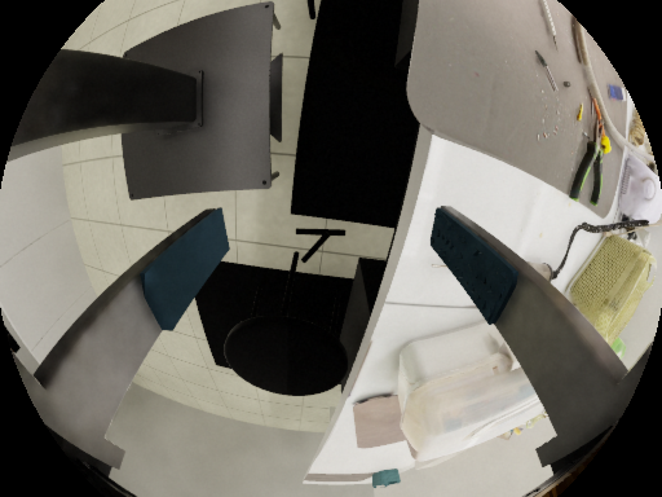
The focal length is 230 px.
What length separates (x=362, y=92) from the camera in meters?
0.723

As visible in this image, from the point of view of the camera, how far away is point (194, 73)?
434 millimetres

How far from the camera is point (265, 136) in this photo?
0.545 m

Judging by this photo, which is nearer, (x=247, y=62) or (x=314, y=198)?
(x=247, y=62)

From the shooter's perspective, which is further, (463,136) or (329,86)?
(329,86)

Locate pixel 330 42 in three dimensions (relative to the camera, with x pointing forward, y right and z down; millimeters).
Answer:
(625, -2, -773)

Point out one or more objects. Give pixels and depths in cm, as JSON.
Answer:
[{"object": "stool", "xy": [296, 356], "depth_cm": 66.6}, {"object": "yellow-green basket", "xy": [582, 298], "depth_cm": 18.7}]

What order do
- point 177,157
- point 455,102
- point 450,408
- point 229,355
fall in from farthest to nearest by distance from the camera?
point 229,355 → point 177,157 → point 450,408 → point 455,102

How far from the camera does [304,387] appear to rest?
2.496 feet

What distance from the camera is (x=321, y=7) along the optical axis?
1.786ft

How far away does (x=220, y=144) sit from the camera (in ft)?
1.799

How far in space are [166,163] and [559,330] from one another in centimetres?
82.4

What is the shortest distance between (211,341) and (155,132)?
1.316m

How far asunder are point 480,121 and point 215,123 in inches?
24.82

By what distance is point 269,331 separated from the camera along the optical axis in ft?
2.019

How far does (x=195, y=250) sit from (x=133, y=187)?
85.7cm

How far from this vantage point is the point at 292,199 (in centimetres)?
91.9

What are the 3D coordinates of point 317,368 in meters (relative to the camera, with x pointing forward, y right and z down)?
(0.695, -0.045, 0.395)
